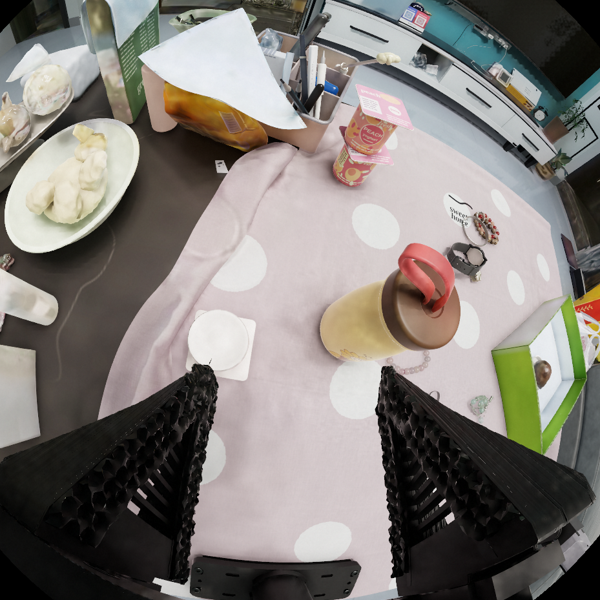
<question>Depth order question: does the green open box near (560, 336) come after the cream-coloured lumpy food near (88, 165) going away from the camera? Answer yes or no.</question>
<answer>Yes.</answer>
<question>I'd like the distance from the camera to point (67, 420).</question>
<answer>About 7.6 in.</answer>
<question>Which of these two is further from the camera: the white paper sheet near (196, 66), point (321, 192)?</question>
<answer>Point (321, 192).</answer>
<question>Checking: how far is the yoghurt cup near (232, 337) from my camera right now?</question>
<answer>About 7.9 in.</answer>
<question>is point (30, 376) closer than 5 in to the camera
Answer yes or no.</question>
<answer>No.</answer>
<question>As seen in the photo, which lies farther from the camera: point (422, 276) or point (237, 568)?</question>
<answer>Point (237, 568).</answer>
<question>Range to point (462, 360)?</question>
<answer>About 13.0 in.</answer>
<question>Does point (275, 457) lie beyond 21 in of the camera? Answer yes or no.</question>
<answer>No.</answer>
